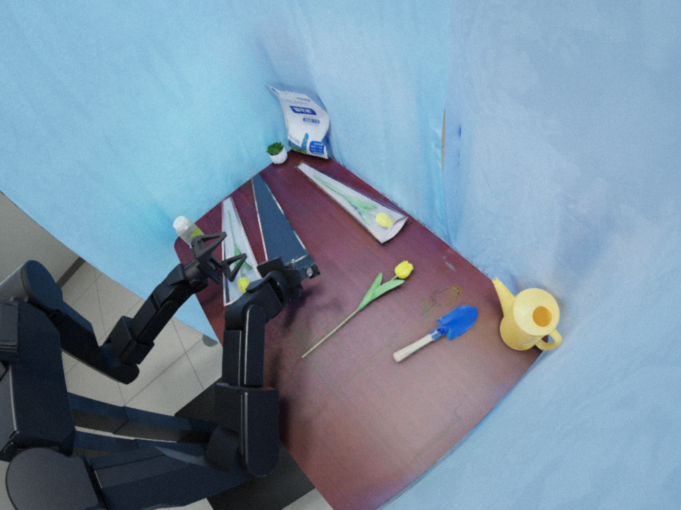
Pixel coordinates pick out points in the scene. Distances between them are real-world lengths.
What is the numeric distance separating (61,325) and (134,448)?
1.043 ft

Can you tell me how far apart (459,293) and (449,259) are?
94 millimetres

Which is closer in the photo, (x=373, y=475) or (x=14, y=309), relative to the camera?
(x=14, y=309)

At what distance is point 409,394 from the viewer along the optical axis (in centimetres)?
61.1

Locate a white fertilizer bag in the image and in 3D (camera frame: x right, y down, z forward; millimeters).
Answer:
(308, 118), at (-104, -439, 960)

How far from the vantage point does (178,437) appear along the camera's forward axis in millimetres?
777

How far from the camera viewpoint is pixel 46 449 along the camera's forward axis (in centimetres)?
23.2

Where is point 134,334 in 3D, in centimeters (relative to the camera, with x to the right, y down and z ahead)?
(-53.1, 20.5, 69.0)

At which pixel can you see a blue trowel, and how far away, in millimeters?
[457, 317], 668 millimeters

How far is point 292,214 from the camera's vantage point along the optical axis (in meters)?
0.94

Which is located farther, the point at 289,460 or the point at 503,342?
the point at 289,460

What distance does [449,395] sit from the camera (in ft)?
1.93

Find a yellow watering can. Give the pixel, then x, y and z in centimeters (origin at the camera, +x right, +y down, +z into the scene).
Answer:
(540,311), at (42.5, 11.9, 58.1)

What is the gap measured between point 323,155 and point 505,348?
0.78m

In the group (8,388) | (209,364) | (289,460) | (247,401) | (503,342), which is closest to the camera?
(8,388)

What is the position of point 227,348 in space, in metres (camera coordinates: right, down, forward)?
(-0.209, 0.173, 0.551)

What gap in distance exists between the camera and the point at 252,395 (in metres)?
0.49

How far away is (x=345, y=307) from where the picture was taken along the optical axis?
747 millimetres

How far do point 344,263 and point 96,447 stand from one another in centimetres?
72.9

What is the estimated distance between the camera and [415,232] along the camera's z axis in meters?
0.81
